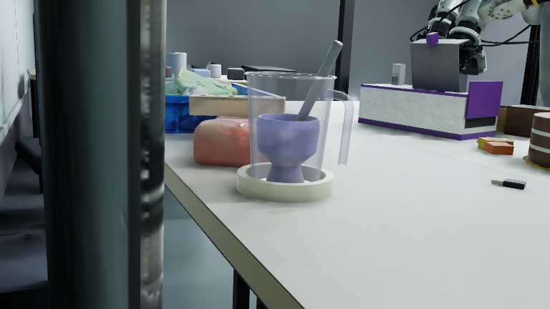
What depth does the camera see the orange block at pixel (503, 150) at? 74.3 centimetres
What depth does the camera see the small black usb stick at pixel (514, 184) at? 54.8 centimetres
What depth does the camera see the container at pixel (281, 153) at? 46.0 centimetres
